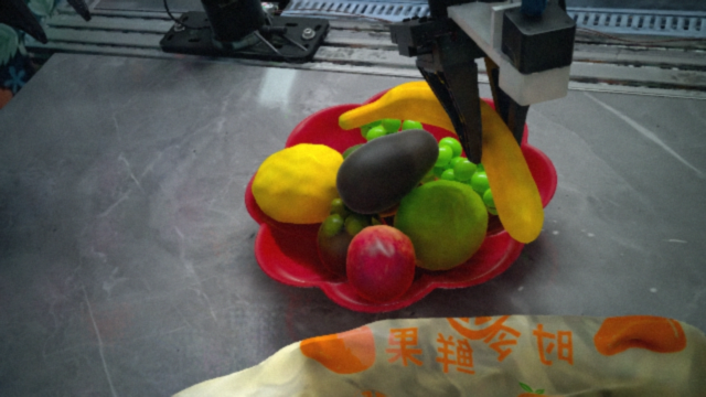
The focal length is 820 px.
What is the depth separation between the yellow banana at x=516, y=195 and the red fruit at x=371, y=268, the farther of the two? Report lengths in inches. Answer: About 3.4in.
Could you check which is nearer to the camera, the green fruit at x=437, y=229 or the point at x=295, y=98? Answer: The green fruit at x=437, y=229.
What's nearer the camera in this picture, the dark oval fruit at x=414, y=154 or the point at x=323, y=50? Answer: The dark oval fruit at x=414, y=154.
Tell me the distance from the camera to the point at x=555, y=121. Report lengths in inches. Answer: About 29.9in.
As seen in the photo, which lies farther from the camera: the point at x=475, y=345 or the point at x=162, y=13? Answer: The point at x=162, y=13.
